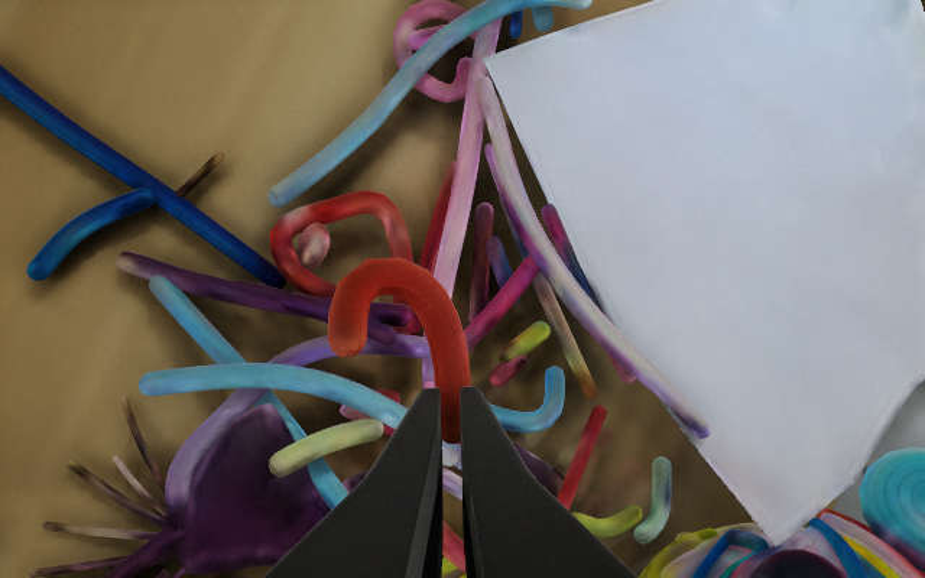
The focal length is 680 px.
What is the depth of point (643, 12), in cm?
22.8
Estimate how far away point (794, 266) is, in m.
0.24
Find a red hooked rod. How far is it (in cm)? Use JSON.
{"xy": [346, 298], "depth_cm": 10.7}
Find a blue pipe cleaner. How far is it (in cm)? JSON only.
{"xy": [83, 143], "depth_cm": 19.3}
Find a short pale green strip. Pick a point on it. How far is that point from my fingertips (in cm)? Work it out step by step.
Where the fingertips would meet: pixel (451, 414), depth ≈ 11.9 cm
Short pale green strip: pixel (281, 468), depth ≈ 18.3 cm
Ahead = object depth - fingertip depth = 18.3 - 11.9 = 6.4 cm
Right of the fingertips ≈ -4.7 cm
Down from the fingertips ≈ 2.7 cm
Distance = √(ahead² + right² + down²) = √(6.4² + (-4.7)² + 2.7²) = 8.4 cm
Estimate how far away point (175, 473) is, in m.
0.19
